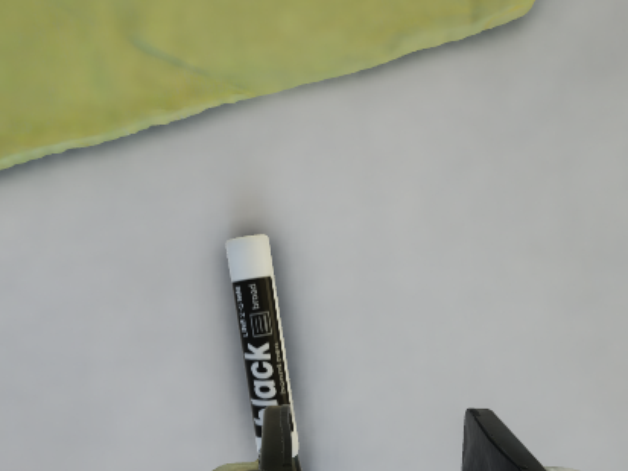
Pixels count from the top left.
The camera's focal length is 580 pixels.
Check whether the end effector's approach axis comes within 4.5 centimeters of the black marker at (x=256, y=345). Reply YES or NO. YES
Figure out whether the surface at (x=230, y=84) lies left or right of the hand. left
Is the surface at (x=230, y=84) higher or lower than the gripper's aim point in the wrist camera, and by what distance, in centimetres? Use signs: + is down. -11.0
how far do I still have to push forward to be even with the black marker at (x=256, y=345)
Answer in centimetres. 7.6
